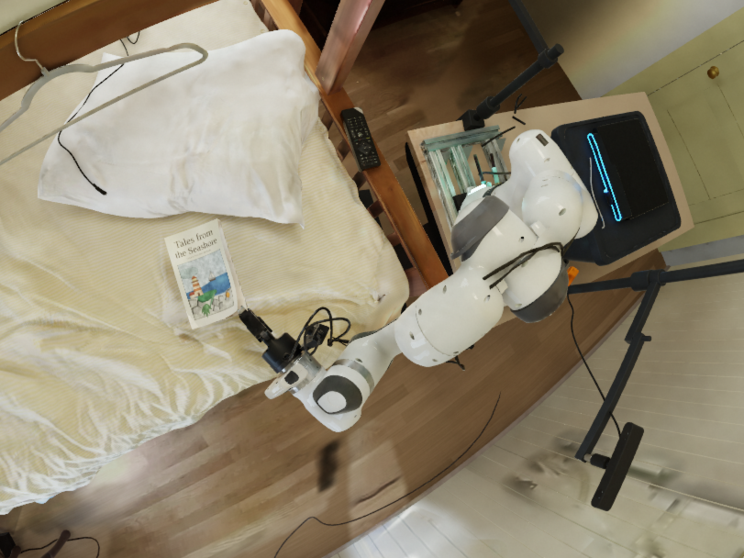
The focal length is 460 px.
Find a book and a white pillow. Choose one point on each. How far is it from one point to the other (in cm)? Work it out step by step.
Book: at (208, 285), depth ≈ 90.8 cm
White pillow: at (230, 146), depth ≈ 96.7 cm
Gap in the image plane ≈ 30.2 cm
Depth gap = 96.7 − 90.8 = 5.9 cm
Straight-line distance = √(gap in the image plane² + depth gap²) = √(30.2² + 5.9²) = 30.8 cm
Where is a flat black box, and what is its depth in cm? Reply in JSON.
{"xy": [628, 165], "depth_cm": 107.2}
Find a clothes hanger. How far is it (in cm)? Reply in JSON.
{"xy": [25, 102], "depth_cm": 50.9}
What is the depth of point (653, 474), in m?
1.093
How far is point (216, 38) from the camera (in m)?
1.173
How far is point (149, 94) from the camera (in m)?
0.935
